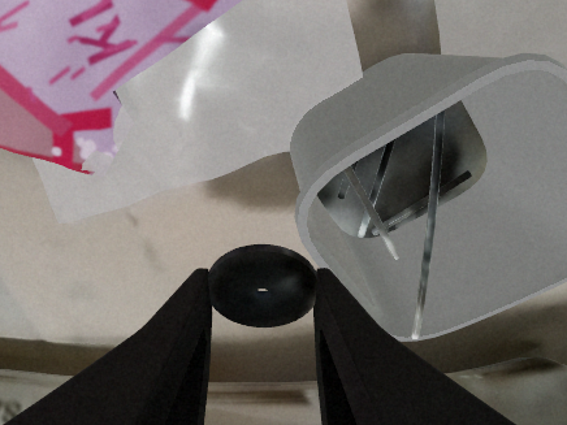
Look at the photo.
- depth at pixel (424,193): 178 mm
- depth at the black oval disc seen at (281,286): 113 mm
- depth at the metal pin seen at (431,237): 153 mm
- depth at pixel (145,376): 66 mm
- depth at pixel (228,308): 118 mm
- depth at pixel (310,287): 114 mm
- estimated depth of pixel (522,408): 200 mm
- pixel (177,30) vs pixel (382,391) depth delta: 65 mm
